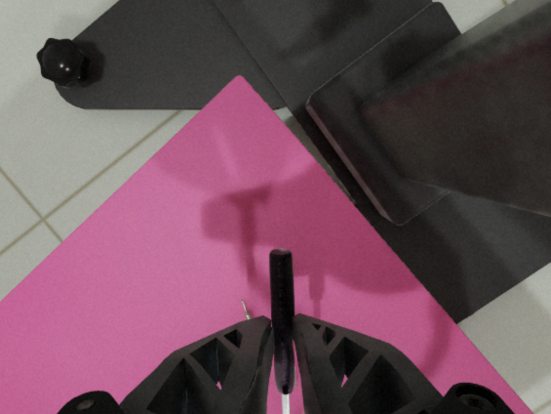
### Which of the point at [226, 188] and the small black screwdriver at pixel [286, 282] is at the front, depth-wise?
the small black screwdriver at pixel [286, 282]

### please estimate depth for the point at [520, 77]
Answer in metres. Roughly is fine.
around 0.16 metres

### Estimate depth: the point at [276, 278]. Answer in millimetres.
around 109 millimetres

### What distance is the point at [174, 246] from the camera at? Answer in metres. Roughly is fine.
around 0.17 metres

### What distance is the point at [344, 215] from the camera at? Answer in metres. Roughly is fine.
around 0.16 metres

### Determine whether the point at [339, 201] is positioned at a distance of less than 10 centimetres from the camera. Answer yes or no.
no

